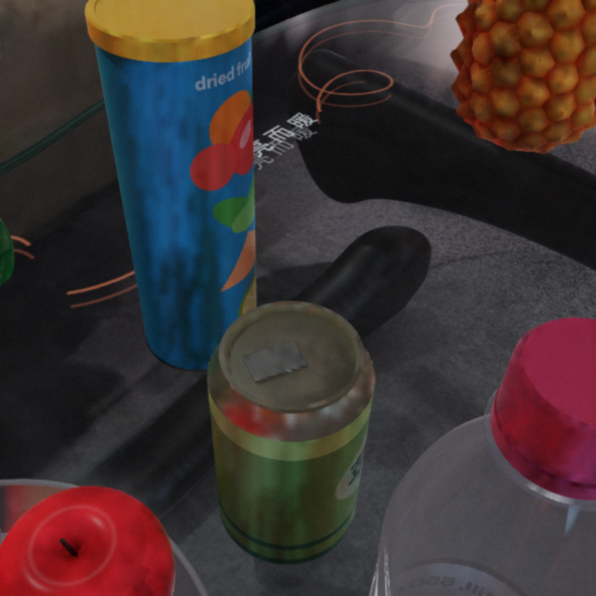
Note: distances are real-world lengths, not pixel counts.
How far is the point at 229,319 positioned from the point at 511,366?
272 mm

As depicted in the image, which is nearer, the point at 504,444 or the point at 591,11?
the point at 504,444

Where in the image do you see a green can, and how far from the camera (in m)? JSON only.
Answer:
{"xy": [297, 393], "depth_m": 0.267}

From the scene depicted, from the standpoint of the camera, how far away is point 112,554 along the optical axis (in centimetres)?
26.2

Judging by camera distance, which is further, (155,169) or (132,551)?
(155,169)

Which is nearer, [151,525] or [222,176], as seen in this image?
[151,525]

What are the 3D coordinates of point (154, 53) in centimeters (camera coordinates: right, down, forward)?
(-5.6, -9.6, 28.1)

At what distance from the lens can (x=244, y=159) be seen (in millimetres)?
339

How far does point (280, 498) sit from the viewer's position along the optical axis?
289mm

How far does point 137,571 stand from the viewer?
0.262 metres

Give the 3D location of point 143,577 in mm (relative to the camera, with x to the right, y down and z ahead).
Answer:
(-56, 102, 263)

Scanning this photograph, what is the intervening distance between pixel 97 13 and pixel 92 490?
0.634ft

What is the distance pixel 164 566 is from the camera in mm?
274

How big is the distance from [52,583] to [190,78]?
0.199 meters

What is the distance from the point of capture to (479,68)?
41.0cm

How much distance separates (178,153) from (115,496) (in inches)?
5.77

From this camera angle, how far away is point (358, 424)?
27.4cm

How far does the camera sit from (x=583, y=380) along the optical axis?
0.427ft
